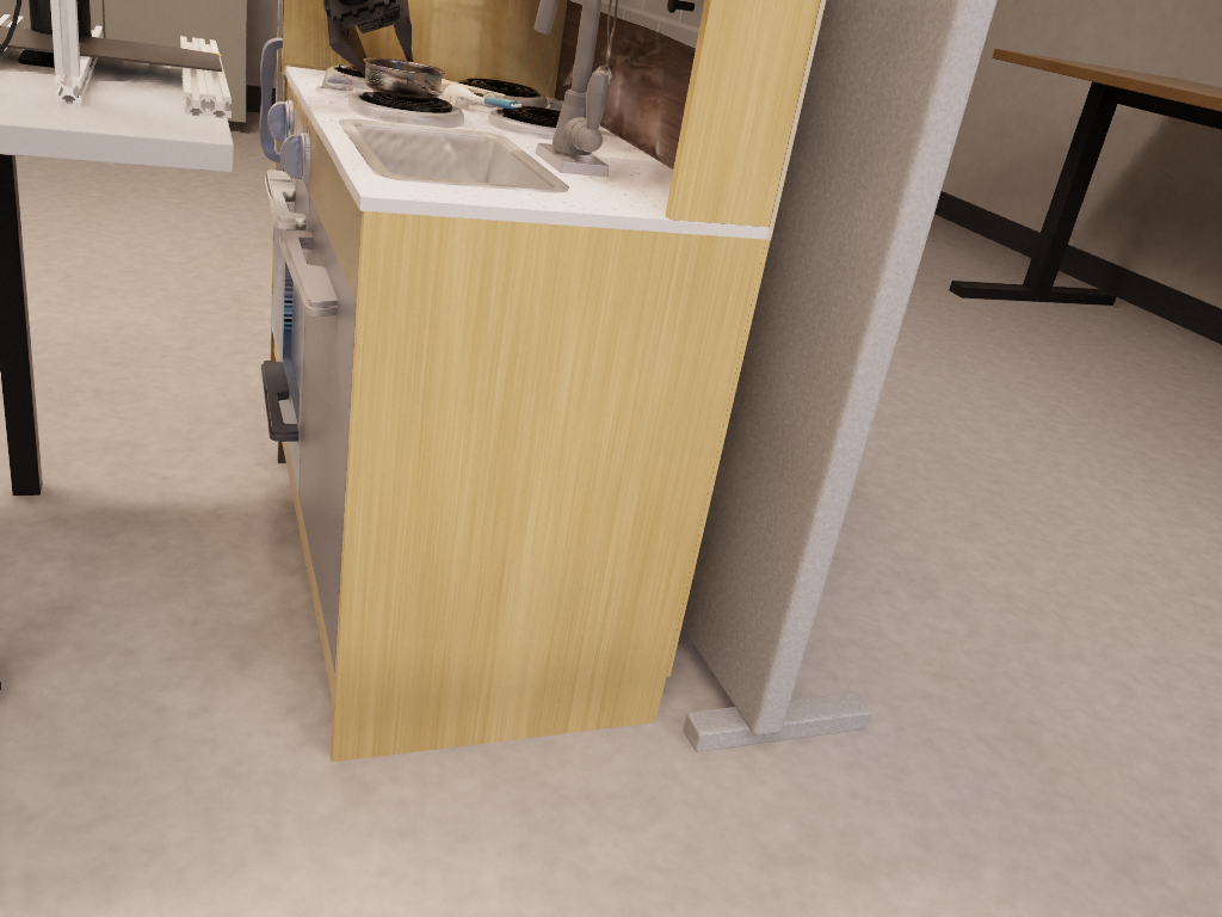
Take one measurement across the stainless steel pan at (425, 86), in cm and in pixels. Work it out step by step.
True size ≈ 8.8 cm
Edge pixels: (365, 73), (441, 84)
Size in the image = √((441 − 365)² + (84 − 73)²) = 77 px
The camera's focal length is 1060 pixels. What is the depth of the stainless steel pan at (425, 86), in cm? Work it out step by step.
Depth = focal length × true size / size in the image = 1060 × 8.8 / 77 = 121.1 cm
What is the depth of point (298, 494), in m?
1.391
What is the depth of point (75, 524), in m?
1.443
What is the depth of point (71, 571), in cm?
134.9
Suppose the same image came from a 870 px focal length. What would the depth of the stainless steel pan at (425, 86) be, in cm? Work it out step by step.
Depth = focal length × true size / size in the image = 870 × 8.8 / 77 = 99.4 cm
